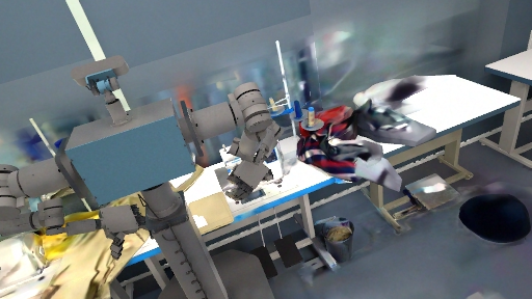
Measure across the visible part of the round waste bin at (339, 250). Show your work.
True size ≈ 19.8 cm
Opposite edges: (325, 243), (354, 229)
Size in the image = √((354 - 325)² + (243 - 229)²) = 32 px
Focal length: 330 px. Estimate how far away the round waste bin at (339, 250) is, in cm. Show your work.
Distance from the camera = focal length × true size / size in the image = 330 × 19.8 / 32 = 204.2 cm
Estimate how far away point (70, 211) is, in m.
1.974
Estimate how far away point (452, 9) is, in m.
2.206
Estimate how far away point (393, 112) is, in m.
1.951
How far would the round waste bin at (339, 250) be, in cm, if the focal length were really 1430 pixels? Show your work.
Distance from the camera = focal length × true size / size in the image = 1430 × 19.8 / 32 = 884.8 cm
